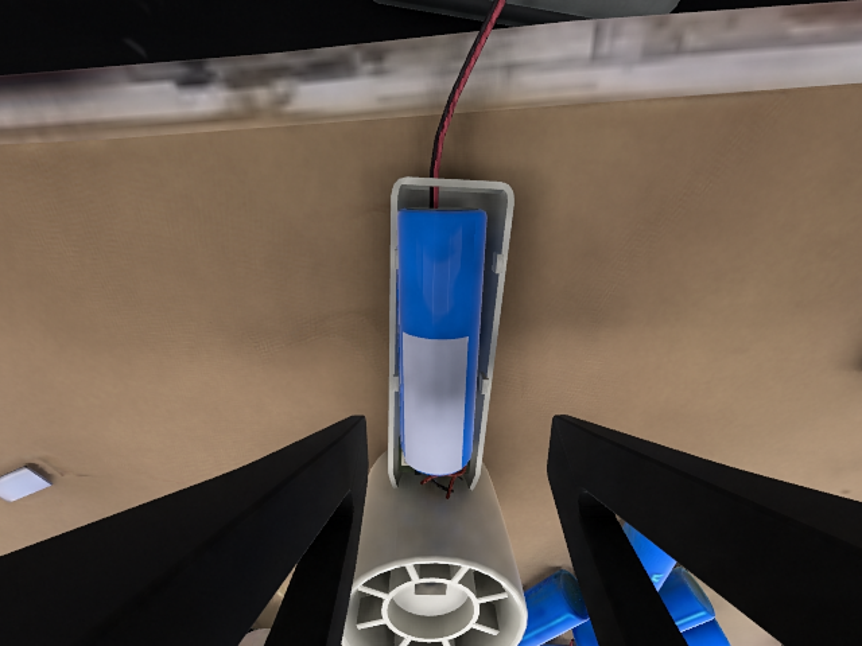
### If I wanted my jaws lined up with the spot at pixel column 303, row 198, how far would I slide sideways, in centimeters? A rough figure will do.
Left 4 centimeters

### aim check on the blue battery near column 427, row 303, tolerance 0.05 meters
Yes

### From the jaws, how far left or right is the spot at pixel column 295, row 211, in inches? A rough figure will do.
Left 2 inches

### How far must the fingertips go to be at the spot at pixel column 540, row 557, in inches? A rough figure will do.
6 inches

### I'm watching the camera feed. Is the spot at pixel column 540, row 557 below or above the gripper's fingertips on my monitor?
Below

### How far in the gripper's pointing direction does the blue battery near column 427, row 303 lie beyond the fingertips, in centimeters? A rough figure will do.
2 centimeters

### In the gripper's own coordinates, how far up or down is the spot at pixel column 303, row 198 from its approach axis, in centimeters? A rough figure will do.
Up 5 centimeters

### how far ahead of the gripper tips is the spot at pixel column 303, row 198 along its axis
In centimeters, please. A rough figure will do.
4 centimeters

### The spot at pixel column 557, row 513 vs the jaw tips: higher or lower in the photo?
Lower

